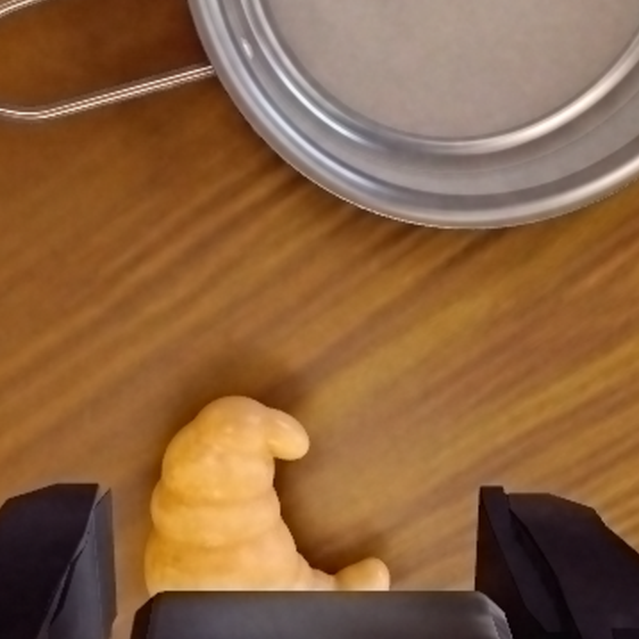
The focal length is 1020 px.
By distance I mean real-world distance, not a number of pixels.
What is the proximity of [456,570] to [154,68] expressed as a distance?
132mm

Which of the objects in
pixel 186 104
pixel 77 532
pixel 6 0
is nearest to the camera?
pixel 77 532

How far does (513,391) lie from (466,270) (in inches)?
1.18

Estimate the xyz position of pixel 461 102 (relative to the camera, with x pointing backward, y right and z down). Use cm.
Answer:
(-20.4, 2.8, -4.2)

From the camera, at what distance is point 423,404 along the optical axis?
0.226 m

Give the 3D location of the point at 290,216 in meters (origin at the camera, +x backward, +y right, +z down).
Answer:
(-0.212, -0.006, -0.021)

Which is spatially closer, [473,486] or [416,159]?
[416,159]

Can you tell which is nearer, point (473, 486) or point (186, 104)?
point (186, 104)

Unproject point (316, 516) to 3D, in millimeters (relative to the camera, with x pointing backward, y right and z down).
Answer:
(-235, -1, 46)

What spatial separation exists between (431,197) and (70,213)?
0.254 feet

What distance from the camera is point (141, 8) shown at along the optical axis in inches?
7.83

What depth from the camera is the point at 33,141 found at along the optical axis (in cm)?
20.7

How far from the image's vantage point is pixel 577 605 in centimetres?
11.3

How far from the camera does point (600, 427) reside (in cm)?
22.8

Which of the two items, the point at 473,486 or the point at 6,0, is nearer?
the point at 6,0

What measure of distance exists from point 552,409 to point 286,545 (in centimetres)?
6.6

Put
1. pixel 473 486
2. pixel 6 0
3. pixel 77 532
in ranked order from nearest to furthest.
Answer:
pixel 77 532
pixel 6 0
pixel 473 486

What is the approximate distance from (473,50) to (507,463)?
0.296 feet

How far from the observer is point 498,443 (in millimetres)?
230

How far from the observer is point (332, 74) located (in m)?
0.202

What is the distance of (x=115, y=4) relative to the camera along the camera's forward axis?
7.82 inches

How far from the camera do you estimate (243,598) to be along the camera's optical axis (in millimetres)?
77

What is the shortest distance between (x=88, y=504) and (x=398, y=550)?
0.119 meters
